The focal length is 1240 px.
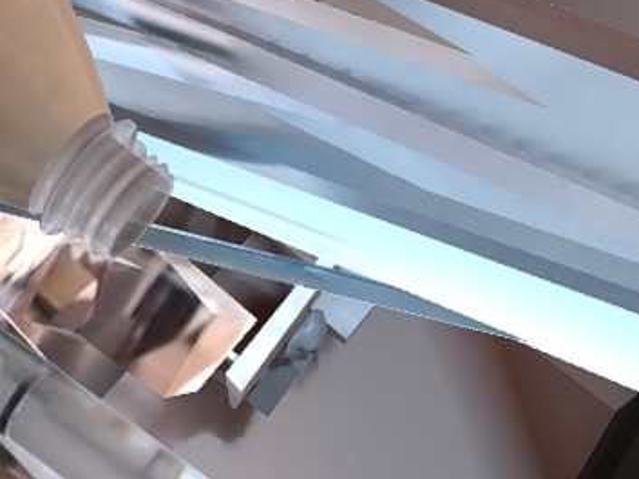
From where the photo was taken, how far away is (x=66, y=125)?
1.054 feet

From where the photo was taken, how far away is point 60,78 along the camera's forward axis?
12.66 inches

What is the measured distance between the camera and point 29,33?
0.32 meters

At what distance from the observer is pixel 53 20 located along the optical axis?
1.066 feet

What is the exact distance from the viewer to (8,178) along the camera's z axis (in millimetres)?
322

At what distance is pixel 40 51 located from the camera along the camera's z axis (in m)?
0.32

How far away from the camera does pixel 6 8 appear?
31.4cm

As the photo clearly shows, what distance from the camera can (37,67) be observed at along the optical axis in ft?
1.04

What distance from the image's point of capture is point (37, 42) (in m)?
0.32
